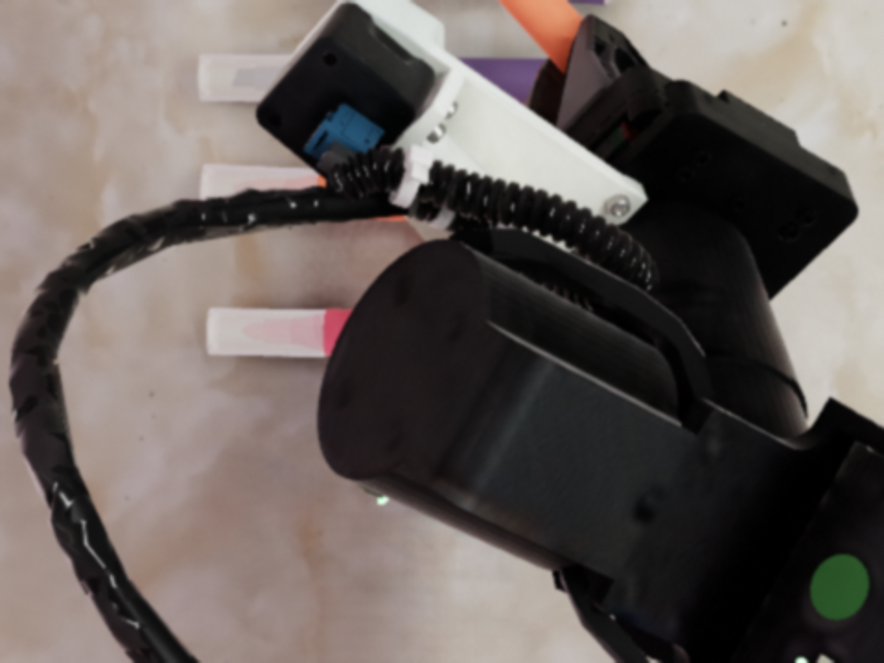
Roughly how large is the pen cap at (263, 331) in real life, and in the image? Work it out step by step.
True size: about 3.6 cm
Edge pixels: (206, 331), (322, 333)
Size in the image = sqrt((322 - 206)^2 + (333 - 331)^2) = 116 px
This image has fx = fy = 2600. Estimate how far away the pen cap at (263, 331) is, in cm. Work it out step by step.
Depth = focal length * true size / size in the image = 2600 * 3.6 / 116 = 80.7 cm
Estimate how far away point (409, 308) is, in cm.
57.5
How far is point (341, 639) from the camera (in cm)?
83.7
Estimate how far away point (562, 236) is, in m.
0.606
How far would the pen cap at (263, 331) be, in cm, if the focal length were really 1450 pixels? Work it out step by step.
Depth = focal length * true size / size in the image = 1450 * 3.6 / 116 = 45.0 cm
